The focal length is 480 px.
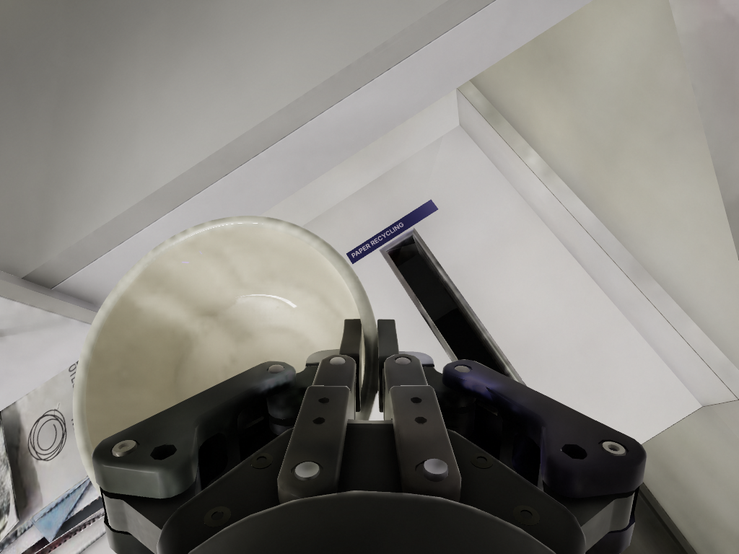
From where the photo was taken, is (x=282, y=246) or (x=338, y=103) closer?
(x=282, y=246)

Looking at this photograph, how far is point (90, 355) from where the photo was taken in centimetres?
20.5

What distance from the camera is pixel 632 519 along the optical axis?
0.376 feet

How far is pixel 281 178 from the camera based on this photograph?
303mm

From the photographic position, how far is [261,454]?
111 mm

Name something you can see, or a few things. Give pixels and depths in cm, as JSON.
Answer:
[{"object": "sky blue booklet", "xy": [50, 519], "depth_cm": 73.2}]

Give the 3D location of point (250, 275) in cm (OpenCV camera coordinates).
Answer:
(-6.0, -0.1, 24.1)

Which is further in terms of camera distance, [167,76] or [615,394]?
[615,394]

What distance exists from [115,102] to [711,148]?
1.132ft

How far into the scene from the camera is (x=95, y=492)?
73.5 cm

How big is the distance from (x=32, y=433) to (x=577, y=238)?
90.6cm

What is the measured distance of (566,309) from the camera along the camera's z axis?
0.718 metres

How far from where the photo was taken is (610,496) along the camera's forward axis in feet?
0.355

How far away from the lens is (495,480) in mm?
103

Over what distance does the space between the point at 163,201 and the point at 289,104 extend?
0.089 metres

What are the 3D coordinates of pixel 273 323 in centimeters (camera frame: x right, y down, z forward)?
(-5.0, 2.4, 24.9)

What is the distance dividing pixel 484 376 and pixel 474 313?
62.0 cm

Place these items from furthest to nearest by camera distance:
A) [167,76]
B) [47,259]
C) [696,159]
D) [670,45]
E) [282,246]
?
[696,159] → [670,45] → [167,76] → [47,259] → [282,246]
